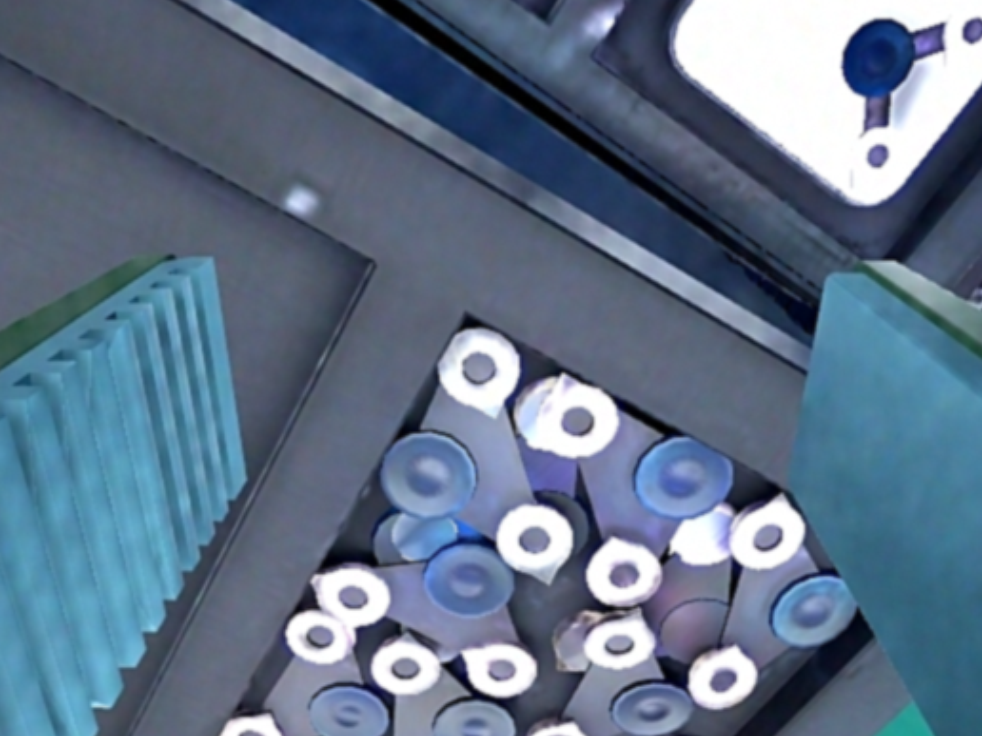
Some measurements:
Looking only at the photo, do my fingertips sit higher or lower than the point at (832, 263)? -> lower
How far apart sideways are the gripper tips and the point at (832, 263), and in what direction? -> right 8.4 centimetres
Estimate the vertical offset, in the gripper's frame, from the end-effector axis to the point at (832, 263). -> down 2.6 centimetres
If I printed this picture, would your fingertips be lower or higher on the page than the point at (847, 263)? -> lower
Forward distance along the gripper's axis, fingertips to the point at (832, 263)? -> 14.1 centimetres
